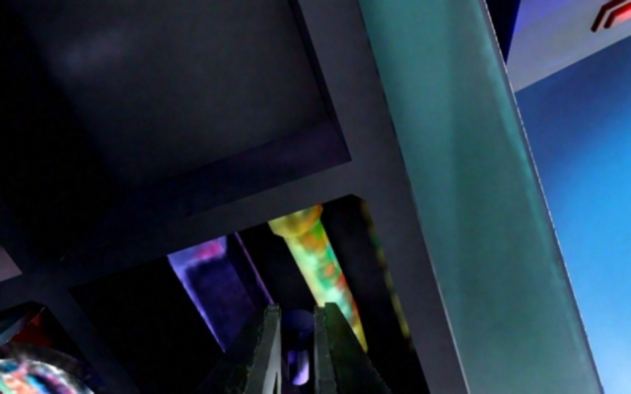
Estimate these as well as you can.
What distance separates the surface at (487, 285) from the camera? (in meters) approximately 0.116 m
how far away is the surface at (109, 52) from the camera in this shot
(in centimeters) approximately 8.7 cm
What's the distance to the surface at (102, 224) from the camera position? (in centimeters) approximately 8.6 cm
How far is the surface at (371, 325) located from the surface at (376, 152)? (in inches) approximately 2.6 in
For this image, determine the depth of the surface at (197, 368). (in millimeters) approximately 113 mm
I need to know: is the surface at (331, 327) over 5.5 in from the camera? no
